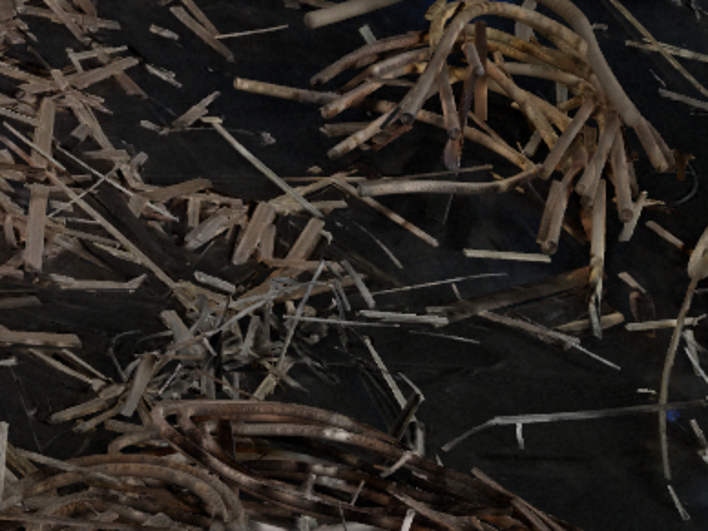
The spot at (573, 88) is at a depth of 3.3 m.
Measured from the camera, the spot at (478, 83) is 3.3 m away.
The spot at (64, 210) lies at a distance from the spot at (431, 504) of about 0.4 m.
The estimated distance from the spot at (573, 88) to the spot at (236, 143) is 0.3 m.
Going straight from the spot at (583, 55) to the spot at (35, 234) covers 0.5 m.
